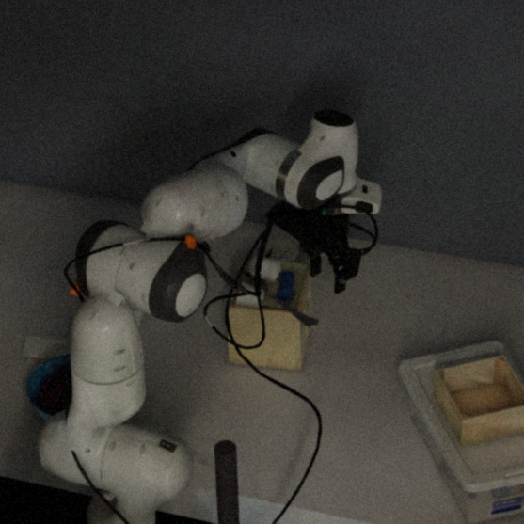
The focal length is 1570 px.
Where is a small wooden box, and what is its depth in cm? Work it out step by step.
Location: (488, 388)
Endpoints: (471, 362), (489, 440)
Size in pixels = √((489 - 471)² + (440 - 362)²) = 80 px
Physical size ≈ 14.6 cm
Depth = focal length × physical size / size in pixels = 1570 × 14.6 / 80 = 286.5 cm
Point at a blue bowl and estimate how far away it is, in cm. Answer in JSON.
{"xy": [48, 367], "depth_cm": 296.2}
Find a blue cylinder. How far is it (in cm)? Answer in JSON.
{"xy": [283, 284], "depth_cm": 297.1}
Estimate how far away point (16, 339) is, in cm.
311.5
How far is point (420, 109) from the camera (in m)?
3.084
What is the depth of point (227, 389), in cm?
297.4
